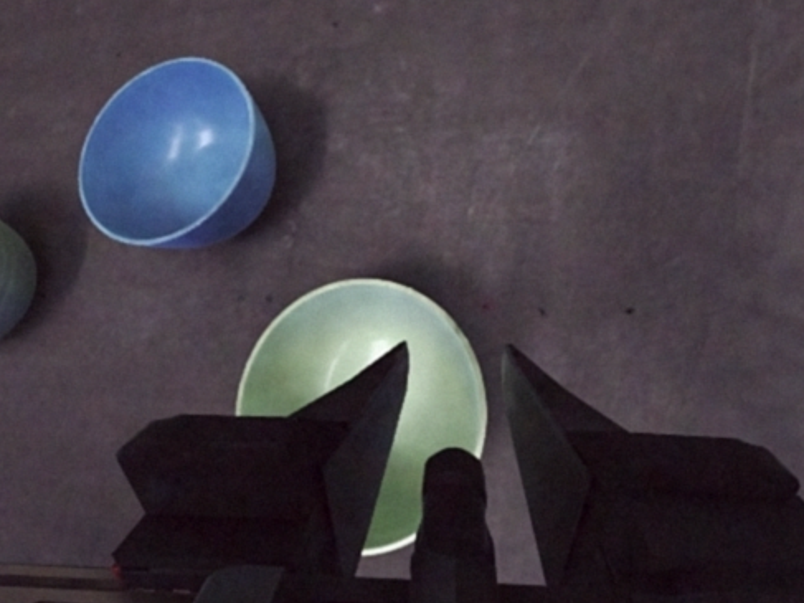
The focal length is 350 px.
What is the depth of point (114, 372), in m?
0.274
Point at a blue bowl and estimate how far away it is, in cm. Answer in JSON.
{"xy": [205, 190], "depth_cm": 28.5}
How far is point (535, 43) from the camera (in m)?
0.259
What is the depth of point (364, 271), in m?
0.251
